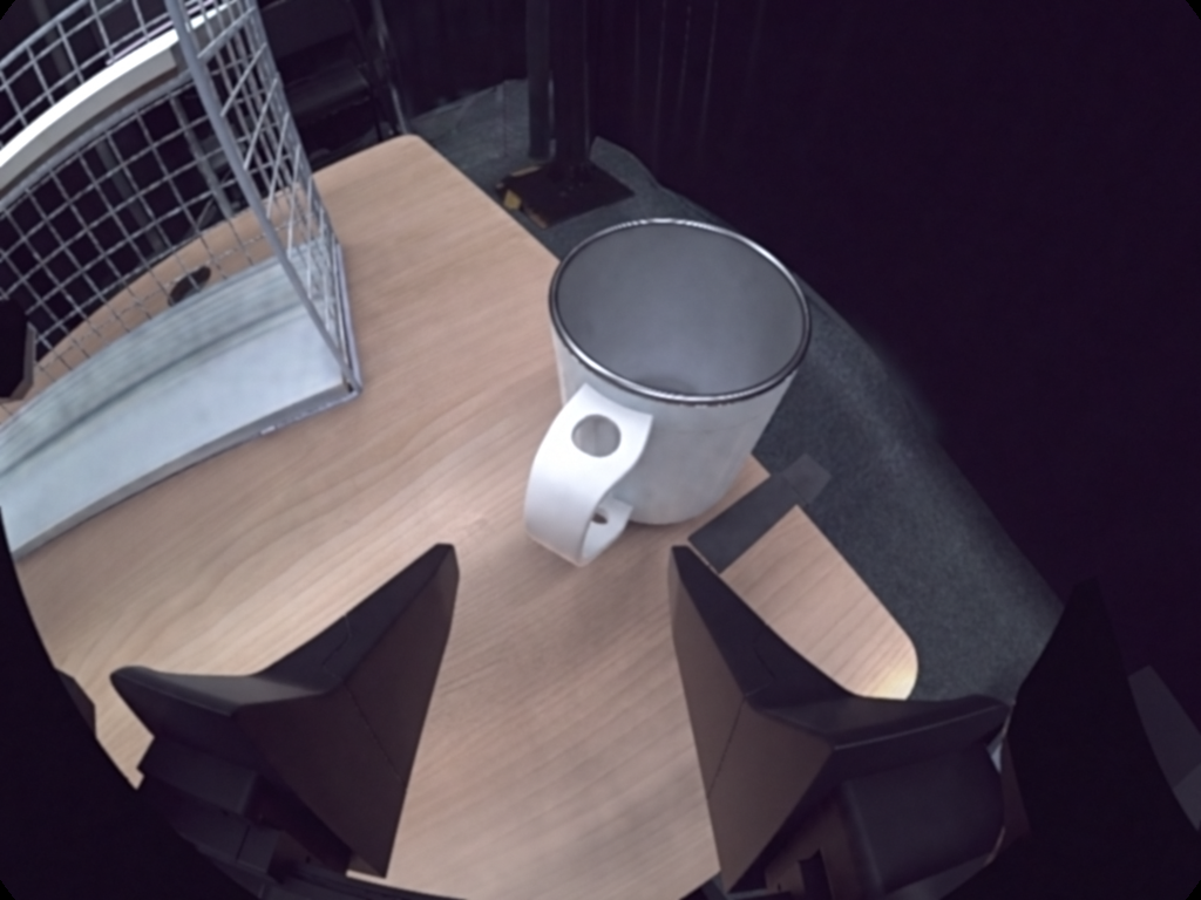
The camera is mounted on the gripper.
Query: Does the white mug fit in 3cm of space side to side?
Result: nope
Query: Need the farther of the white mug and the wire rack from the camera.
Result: the wire rack
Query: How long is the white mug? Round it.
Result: 12cm
